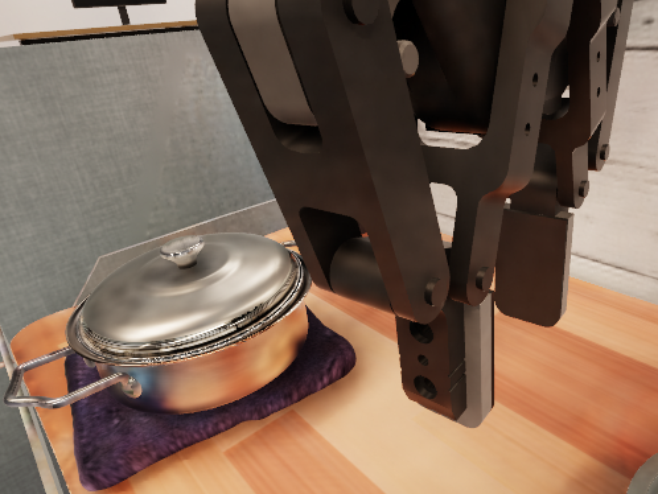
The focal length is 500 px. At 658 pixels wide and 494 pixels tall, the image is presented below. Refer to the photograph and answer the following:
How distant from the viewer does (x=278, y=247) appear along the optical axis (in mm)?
226

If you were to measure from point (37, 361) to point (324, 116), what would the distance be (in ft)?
0.58

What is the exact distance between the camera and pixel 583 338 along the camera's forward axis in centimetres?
21.7

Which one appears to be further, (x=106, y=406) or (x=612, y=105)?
(x=106, y=406)

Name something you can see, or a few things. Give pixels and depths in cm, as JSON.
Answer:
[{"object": "silver pot lid", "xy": [204, 303], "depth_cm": 19.0}, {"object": "metal pot", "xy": [276, 353], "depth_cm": 20.0}]

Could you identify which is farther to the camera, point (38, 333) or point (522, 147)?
point (38, 333)

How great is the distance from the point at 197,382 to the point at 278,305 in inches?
1.53

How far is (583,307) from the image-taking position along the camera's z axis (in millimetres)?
239

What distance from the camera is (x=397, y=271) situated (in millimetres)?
78

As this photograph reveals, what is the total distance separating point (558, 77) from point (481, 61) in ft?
0.12

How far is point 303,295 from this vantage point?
0.679ft

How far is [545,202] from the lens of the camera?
0.14 metres

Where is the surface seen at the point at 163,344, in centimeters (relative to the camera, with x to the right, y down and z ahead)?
(-5.6, 3.3, 18.1)

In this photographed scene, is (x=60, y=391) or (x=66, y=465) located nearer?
(x=66, y=465)

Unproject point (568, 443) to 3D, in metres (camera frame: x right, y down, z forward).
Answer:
(0.084, 0.069, 0.168)

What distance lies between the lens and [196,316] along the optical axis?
18.5 centimetres

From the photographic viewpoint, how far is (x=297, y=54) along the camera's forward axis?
6.2cm

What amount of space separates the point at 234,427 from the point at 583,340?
0.507 ft
